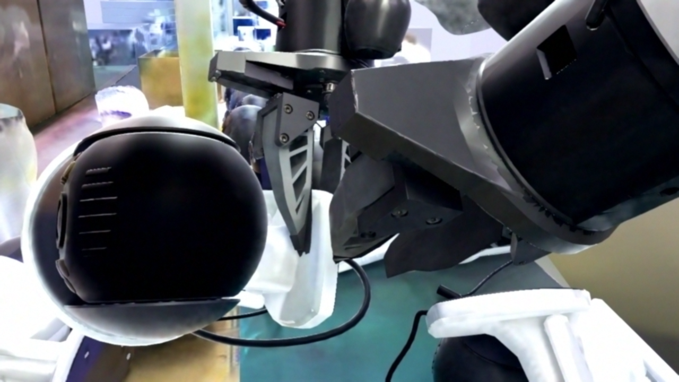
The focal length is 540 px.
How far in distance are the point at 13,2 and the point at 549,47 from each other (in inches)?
57.10

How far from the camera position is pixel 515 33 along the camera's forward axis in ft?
0.65

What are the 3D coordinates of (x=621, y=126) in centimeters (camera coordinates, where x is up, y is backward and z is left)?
(1.6, -13.5, -7.1)

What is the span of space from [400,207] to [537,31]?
67 mm

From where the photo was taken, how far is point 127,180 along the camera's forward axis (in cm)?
19.8

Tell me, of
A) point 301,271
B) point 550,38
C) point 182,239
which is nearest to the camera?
point 550,38

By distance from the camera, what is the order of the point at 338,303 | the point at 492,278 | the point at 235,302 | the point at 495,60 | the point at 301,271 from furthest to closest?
the point at 492,278, the point at 338,303, the point at 301,271, the point at 235,302, the point at 495,60

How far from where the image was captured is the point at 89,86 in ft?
5.89

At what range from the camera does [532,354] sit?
314 millimetres

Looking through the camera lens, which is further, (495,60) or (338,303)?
(338,303)

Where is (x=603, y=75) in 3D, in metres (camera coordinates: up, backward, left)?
(0.029, -0.134, -0.066)

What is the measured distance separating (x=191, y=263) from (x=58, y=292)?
7.9 cm

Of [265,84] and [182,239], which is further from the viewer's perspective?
[265,84]

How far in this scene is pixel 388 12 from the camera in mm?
295

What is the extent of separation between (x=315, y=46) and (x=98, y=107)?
3.715 feet

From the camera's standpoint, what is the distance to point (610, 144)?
13.9 centimetres

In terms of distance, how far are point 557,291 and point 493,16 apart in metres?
0.18

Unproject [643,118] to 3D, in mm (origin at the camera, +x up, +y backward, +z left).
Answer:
(18, -131, -75)

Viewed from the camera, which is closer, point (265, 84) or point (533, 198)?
point (533, 198)

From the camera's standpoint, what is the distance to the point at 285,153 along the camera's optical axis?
0.32 metres

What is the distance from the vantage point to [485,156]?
0.524 ft

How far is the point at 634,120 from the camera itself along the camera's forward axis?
13.3 centimetres

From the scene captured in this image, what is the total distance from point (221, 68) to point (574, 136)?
0.729 feet
